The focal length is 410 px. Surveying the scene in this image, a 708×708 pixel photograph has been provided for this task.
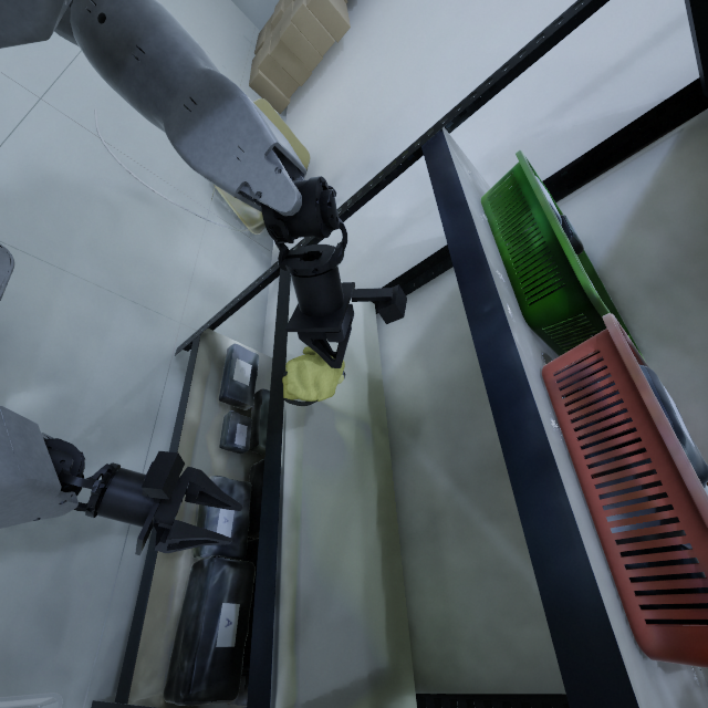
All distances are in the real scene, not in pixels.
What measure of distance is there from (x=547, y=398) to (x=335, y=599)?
459 millimetres

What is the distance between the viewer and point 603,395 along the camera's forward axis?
16.54 inches

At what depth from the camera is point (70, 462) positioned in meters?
0.451

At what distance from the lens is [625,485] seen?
377mm

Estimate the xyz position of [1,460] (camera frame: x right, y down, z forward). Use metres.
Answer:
(-0.309, 0.094, 0.356)

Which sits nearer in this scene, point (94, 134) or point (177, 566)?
point (177, 566)

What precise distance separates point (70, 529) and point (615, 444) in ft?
3.472

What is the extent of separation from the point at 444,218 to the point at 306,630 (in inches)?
25.68

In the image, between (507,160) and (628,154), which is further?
(507,160)

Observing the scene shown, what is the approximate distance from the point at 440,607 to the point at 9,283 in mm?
1229

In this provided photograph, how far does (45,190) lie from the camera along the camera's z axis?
3.914 ft

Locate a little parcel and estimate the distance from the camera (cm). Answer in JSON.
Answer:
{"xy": [242, 425], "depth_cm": 111.5}

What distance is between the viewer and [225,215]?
1.750 metres

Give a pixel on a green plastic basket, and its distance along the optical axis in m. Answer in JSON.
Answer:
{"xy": [581, 273], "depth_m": 0.490}

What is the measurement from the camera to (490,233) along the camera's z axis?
648mm

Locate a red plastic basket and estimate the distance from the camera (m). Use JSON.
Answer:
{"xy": [644, 409], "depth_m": 0.386}

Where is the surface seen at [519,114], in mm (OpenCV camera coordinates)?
(439, -635, 1076)

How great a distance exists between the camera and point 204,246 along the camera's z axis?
5.172ft

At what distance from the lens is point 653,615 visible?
0.329 metres

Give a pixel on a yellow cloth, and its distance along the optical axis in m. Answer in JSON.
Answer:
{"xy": [314, 387], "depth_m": 0.562}

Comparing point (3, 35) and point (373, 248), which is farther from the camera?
point (373, 248)
